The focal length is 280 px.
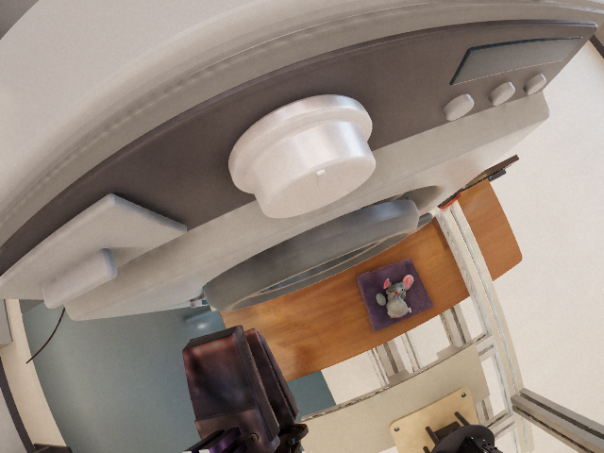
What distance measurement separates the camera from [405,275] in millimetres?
475

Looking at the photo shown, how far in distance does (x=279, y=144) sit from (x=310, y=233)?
111 millimetres

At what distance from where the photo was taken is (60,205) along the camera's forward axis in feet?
0.20

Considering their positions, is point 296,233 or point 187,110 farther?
point 296,233

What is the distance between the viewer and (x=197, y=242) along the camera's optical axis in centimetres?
13.4

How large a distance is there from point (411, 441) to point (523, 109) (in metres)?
0.47

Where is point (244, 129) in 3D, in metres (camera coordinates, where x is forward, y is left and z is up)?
(0.074, 0.016, 0.026)

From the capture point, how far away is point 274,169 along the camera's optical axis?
7.5 cm

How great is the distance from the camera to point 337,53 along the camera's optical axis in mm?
60

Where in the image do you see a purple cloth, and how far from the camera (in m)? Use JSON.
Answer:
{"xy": [419, 295], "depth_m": 0.466}

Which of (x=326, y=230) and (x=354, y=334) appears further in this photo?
(x=354, y=334)

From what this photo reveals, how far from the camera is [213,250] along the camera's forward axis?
135mm

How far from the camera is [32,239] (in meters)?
0.07

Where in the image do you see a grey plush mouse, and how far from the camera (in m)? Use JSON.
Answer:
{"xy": [398, 293], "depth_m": 0.429}

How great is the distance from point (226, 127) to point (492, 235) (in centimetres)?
56.9

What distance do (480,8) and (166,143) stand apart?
97mm

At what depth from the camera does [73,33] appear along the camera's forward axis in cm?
4.8

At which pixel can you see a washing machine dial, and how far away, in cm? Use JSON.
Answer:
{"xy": [317, 154], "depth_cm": 7.1}

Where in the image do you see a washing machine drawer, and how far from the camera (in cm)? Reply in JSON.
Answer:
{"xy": [88, 253], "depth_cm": 8.8}

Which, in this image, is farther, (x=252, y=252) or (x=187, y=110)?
(x=252, y=252)

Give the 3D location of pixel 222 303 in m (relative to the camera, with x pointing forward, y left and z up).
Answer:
(0.219, 0.065, -0.062)
